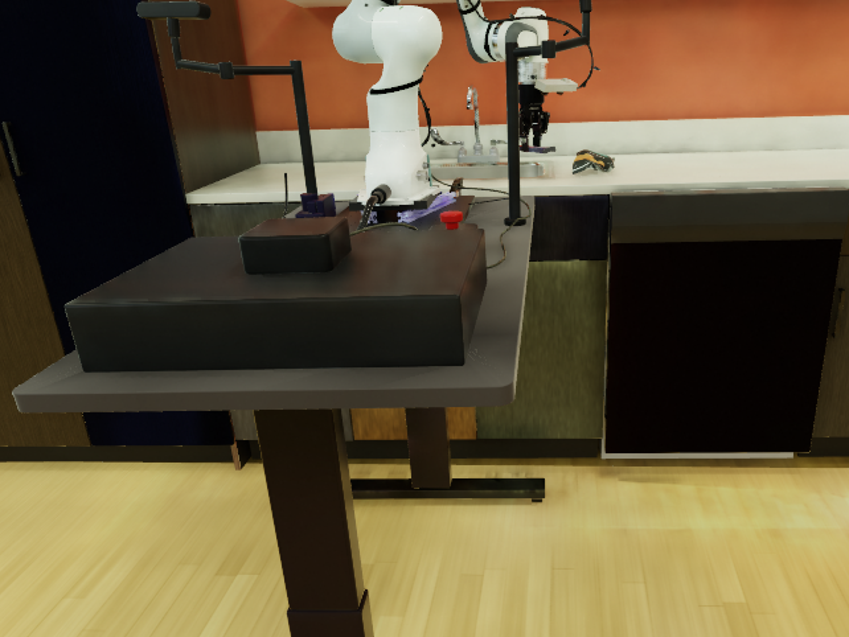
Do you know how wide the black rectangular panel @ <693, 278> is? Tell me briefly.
About 0.60 m, judging by the image.
